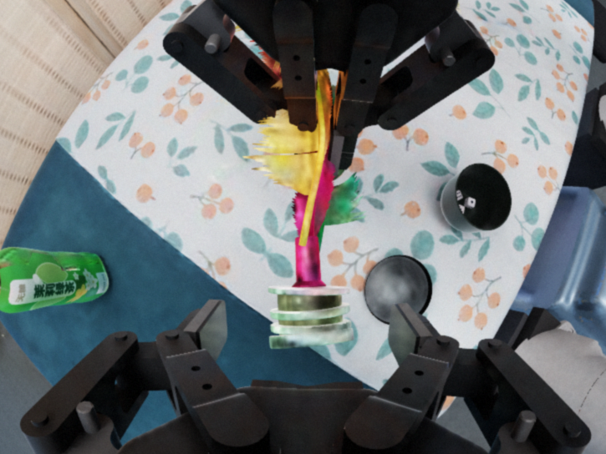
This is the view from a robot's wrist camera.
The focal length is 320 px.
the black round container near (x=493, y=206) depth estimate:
0.344 m
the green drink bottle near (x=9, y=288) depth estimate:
0.196 m
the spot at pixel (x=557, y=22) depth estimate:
0.418 m
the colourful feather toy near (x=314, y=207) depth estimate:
0.151 m
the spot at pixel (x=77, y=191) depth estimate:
0.389 m
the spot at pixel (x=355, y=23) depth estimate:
0.087 m
